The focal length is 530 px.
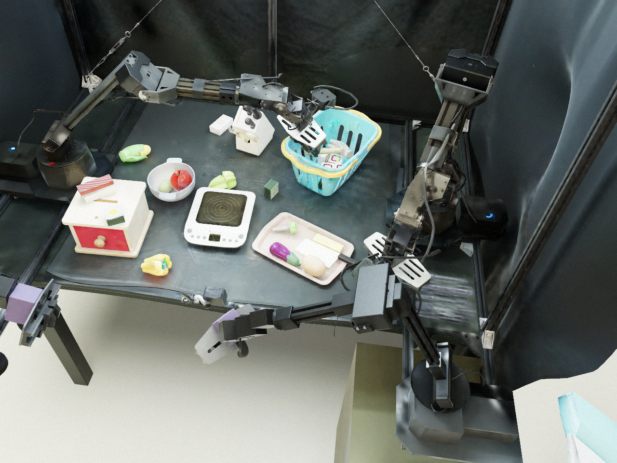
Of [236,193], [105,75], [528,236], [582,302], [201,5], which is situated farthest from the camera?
[105,75]

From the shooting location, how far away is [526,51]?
1.199m

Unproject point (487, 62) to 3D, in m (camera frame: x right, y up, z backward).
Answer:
(0.343, 0.323, -1.019)

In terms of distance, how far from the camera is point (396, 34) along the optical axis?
57.93 inches

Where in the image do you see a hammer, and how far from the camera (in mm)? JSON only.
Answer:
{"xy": [341, 148], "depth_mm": 1458}

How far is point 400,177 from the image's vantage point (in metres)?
1.497

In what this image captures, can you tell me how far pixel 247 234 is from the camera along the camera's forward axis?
4.356ft

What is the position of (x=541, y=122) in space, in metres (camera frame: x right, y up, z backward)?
(0.531, 0.249, -1.211)

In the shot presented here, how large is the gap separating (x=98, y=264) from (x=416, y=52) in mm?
1022

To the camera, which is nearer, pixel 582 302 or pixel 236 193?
pixel 582 302

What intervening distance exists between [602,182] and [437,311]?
0.500 m

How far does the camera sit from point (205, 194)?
136.6cm

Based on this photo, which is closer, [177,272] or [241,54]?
[177,272]

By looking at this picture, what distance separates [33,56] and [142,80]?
47.1cm

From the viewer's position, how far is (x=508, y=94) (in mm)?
1289

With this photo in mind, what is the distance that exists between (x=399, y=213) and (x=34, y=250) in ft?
2.855

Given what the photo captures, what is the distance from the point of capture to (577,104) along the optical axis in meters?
0.873

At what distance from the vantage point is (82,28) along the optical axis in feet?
5.158
